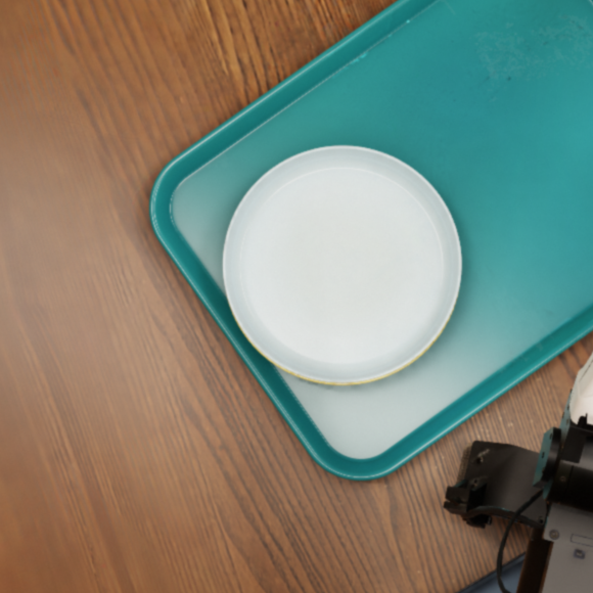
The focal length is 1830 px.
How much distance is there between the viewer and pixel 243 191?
145.2 centimetres

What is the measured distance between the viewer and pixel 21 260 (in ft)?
4.778

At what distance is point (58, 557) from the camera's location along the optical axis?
143.3 centimetres

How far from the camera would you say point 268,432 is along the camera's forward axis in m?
1.437

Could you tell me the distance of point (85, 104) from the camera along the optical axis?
146.7 cm

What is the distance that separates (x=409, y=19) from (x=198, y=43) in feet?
0.559

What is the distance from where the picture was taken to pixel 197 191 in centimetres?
145.3

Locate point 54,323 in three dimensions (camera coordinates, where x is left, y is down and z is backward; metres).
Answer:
(0.192, 0.021, -1.451)

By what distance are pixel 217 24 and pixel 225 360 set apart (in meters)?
0.271

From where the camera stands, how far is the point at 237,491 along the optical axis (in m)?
1.433

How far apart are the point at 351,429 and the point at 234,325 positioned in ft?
0.402

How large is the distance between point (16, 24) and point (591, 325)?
0.519m

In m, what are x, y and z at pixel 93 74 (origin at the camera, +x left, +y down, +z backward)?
(0.163, -0.179, -1.469)

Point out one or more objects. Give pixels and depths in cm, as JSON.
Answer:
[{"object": "white plate", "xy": [319, 288], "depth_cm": 142.4}]

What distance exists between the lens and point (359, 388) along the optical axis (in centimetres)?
143.4
